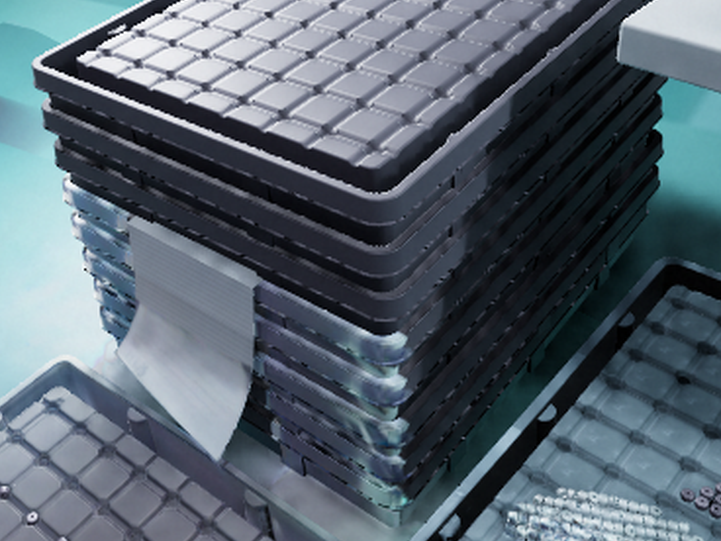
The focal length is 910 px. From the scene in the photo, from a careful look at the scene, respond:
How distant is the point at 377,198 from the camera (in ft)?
1.105

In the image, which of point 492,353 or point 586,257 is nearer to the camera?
point 492,353

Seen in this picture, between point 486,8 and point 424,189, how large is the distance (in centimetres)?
14.9

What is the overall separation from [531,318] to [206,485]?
18.9 cm

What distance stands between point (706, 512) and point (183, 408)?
0.795 feet

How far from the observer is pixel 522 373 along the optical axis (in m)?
0.543

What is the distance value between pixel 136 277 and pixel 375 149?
0.170 m

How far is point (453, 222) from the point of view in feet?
1.247

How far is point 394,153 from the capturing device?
1.192 ft

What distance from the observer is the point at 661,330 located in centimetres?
52.9

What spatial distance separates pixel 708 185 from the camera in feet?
2.220

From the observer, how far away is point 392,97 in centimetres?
39.4

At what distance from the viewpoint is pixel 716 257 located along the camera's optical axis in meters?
0.619

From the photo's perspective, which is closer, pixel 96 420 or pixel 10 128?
pixel 96 420

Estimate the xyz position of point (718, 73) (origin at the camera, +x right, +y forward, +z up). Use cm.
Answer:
(12.7, 34.7, 7.2)

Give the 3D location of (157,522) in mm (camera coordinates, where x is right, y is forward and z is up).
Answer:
(-96, 436, -118)

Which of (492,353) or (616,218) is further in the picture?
(616,218)
